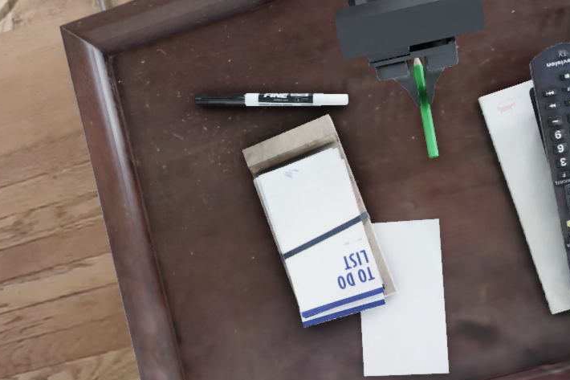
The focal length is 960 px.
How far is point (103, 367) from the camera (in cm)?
155.3
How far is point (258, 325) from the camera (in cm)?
82.8
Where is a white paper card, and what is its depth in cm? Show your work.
Location: (417, 253)
Edges: (398, 221), (406, 374)
Span in the image = sqrt((406 - 398)^2 + (374 - 221)^2) = 153 px
Physical span: about 12.7 cm
Depth = focal length * physical span / span in the image = 960 * 12.7 / 153 = 79.7 cm
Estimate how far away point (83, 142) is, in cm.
159.7
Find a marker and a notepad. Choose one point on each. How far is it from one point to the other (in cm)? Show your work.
Marker: pixel (270, 100), depth: about 83.4 cm
Notepad: pixel (305, 174), depth: about 80.8 cm
Offset in the image plane: about 7.2 cm
Depth offset = 83.4 - 80.8 = 2.6 cm
Straight-line distance = sqrt(offset in the image plane^2 + depth offset^2) = sqrt(7.2^2 + 2.6^2) = 7.7 cm
